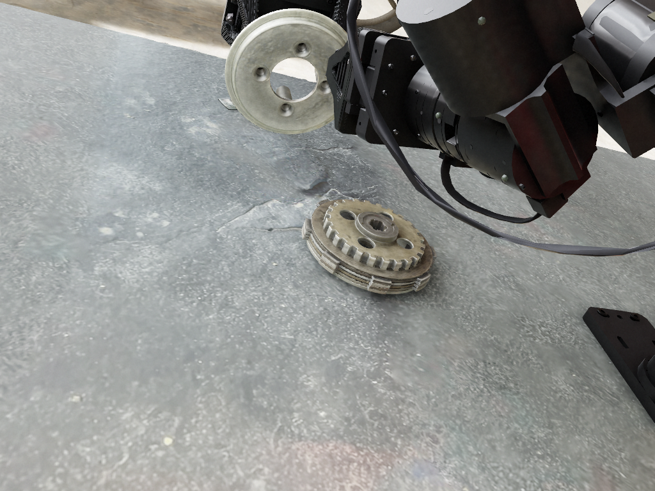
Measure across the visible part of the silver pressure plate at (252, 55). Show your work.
True size ≈ 10.5 cm
Edge pixels: (273, 132), (293, 8)
Apparent size = √((293 − 273)² + (132 − 8)²) = 126 px
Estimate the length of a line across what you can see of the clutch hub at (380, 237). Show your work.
True size ≈ 8.8 cm
Edge pixels: (325, 214), (422, 255)
Apparent size = √((422 − 325)² + (255 − 214)²) = 105 px
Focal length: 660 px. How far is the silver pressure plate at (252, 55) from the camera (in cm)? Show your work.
Depth = focal length × true size ÷ apparent size = 660 × 10.5 ÷ 126 = 55.0 cm
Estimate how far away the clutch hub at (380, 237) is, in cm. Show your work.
Depth = focal length × true size ÷ apparent size = 660 × 8.8 ÷ 105 = 55.3 cm
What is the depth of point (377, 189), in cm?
68.0
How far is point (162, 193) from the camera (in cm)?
55.0
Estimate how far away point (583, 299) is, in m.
0.633
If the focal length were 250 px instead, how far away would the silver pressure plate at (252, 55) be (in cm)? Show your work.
Depth = focal length × true size ÷ apparent size = 250 × 10.5 ÷ 126 = 20.8 cm
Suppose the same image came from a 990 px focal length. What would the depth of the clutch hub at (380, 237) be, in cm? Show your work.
Depth = focal length × true size ÷ apparent size = 990 × 8.8 ÷ 105 = 83.0 cm
